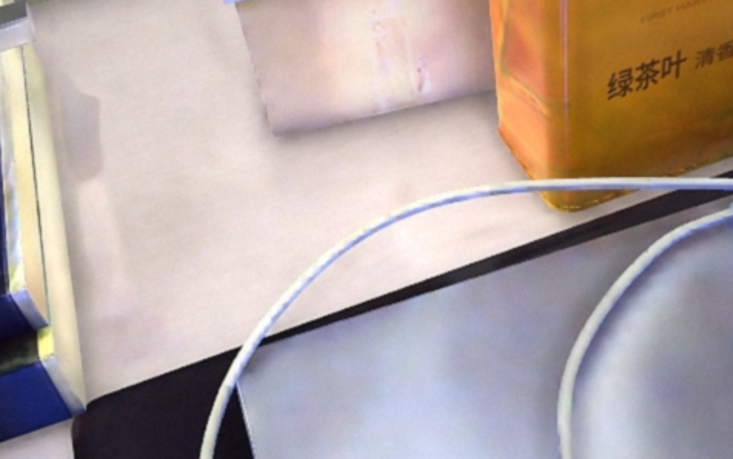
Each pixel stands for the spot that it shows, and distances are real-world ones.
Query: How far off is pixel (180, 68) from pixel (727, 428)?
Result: 29.6 cm.
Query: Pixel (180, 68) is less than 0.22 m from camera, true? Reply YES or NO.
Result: NO.
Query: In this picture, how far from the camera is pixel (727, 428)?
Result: 24.3 cm.
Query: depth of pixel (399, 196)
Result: 36.2 cm.
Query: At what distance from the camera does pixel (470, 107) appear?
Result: 39.4 cm.
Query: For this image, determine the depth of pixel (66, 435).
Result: 30.8 cm.
